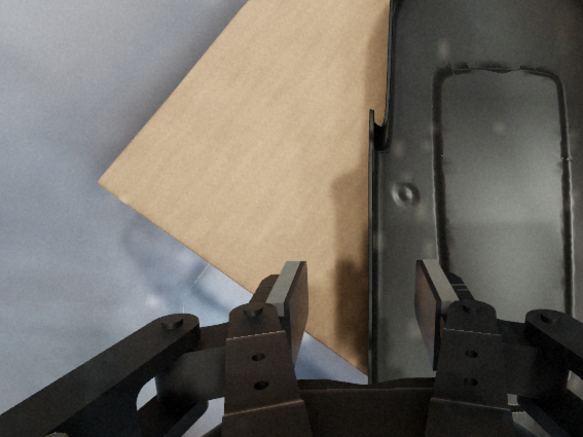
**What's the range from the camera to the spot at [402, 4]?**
Its depth is about 0.243 metres.

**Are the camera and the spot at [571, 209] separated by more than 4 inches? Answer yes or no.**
yes

